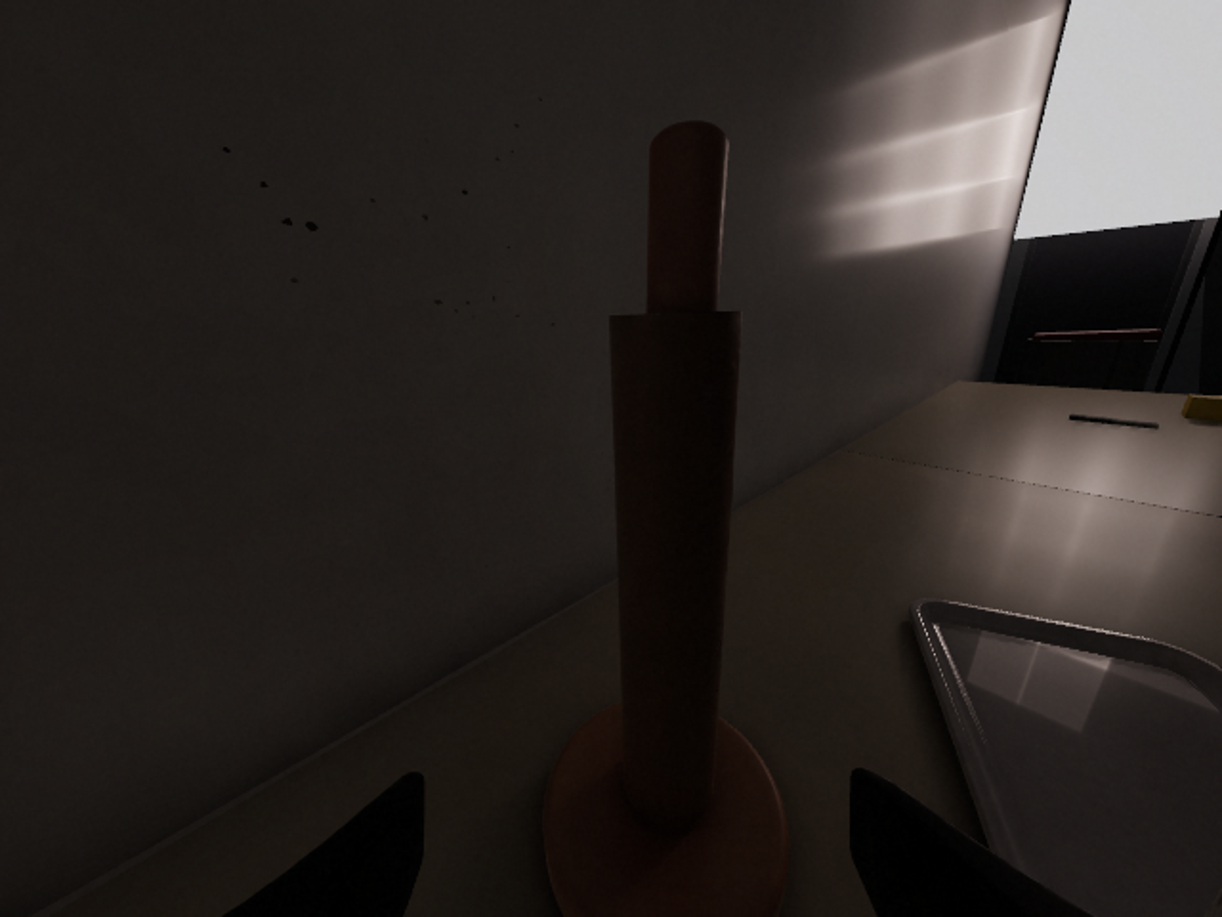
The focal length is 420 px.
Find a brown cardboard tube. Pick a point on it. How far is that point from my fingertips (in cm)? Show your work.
Where the fingertips would meet: pixel (634, 815), depth ≈ 10.1 cm
Brown cardboard tube: pixel (653, 373), depth ≈ 14.5 cm
Forward = object depth - fingertip depth = 14.5 - 10.1 = 4.4 cm
Right of the fingertips ≈ 0.9 cm
Down from the fingertips ≈ -11.4 cm
Straight-line distance = √(forward² + right² + down²) = √(4.4² + 0.9² + (-11.4)²) = 12.3 cm
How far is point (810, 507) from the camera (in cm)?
62.0
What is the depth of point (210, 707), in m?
0.234
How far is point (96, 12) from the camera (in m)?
0.166
